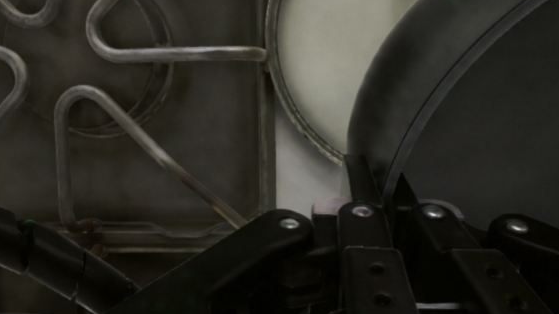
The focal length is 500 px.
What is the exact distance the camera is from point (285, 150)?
302 mm

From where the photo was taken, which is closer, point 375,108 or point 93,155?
point 375,108

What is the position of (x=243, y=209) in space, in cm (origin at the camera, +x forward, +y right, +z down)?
(32.7, -2.3, 3.4)

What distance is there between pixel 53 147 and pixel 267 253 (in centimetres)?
26.5

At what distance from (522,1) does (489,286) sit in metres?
0.07

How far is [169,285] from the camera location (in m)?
0.10

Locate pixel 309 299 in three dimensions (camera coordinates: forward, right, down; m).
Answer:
(0.123, 0.007, 0.035)

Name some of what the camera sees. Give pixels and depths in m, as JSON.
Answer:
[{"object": "grate", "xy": [189, 54], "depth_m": 0.263}]

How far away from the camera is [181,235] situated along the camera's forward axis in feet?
1.00

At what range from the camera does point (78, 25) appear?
28.6 centimetres

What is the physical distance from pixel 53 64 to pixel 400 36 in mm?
207

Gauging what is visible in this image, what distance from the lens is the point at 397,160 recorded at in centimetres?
13.3

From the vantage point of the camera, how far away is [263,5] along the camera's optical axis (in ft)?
0.95

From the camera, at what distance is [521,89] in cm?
21.0

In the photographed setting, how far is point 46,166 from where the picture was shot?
33.1 cm

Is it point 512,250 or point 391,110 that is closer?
point 512,250

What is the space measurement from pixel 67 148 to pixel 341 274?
0.698 feet

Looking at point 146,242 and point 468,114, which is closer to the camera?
point 468,114
